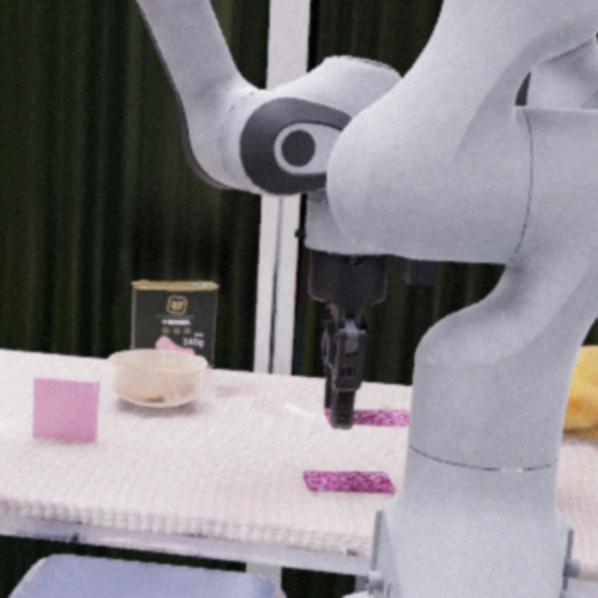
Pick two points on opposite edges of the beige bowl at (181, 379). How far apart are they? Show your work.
Real span ≈ 10.7 cm
Edge pixels: (111, 379), (202, 379)
Apparent span = 202 - 111 = 91 px
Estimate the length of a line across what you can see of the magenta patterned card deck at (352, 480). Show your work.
Real span ≈ 8.8 cm
Edge pixels: (305, 479), (392, 481)
Apparent span = √((392 - 305)² + (481 - 479)²) = 87 px
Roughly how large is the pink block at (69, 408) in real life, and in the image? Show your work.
Real span ≈ 7.0 cm
Edge pixels: (33, 407), (97, 410)
Apparent span = √((97 - 33)² + (410 - 407)²) = 64 px
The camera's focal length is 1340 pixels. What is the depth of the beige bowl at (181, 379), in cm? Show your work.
Depth = focal length · real span / apparent span = 1340 · 10.7 / 91 = 157.6 cm
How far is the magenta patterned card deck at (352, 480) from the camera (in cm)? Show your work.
Depth = focal length · real span / apparent span = 1340 · 8.8 / 87 = 135.5 cm
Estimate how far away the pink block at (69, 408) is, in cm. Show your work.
Depth = focal length · real span / apparent span = 1340 · 7.0 / 64 = 146.6 cm
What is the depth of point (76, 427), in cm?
144.2
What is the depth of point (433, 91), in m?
0.888
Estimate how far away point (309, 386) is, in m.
1.741
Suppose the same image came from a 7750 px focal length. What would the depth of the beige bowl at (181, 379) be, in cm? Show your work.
Depth = focal length · real span / apparent span = 7750 · 10.7 / 91 = 911.3 cm
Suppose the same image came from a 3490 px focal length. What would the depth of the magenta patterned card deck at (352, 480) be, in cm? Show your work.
Depth = focal length · real span / apparent span = 3490 · 8.8 / 87 = 353.0 cm
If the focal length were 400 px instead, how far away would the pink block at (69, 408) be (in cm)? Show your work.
Depth = focal length · real span / apparent span = 400 · 7.0 / 64 = 43.8 cm
